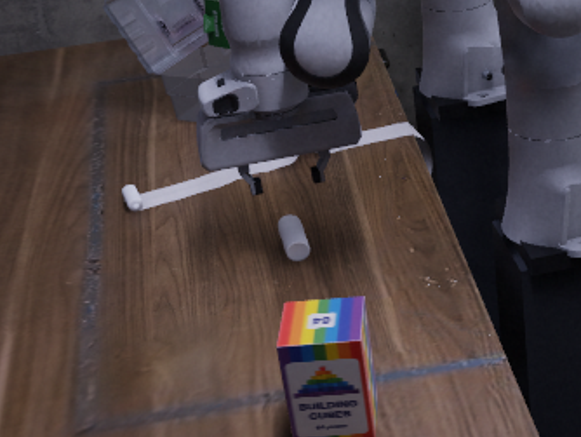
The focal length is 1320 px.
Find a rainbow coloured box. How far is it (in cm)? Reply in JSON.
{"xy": [341, 394], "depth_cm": 131.0}
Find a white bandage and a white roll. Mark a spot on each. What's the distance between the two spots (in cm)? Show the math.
White bandage: at (134, 202), depth ~ 183.1 cm
White roll: at (293, 234), depth ~ 168.5 cm
Difference in the image plane ~ 24.3 cm
Depth difference = 183.1 - 168.5 = 14.6 cm
Total distance = sqrt(difference in the image plane**2 + depth difference**2) = sqrt(24.3**2 + 14.6**2) = 28.3 cm
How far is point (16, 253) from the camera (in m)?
1.761
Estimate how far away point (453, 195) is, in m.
2.117
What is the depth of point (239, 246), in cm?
172.9
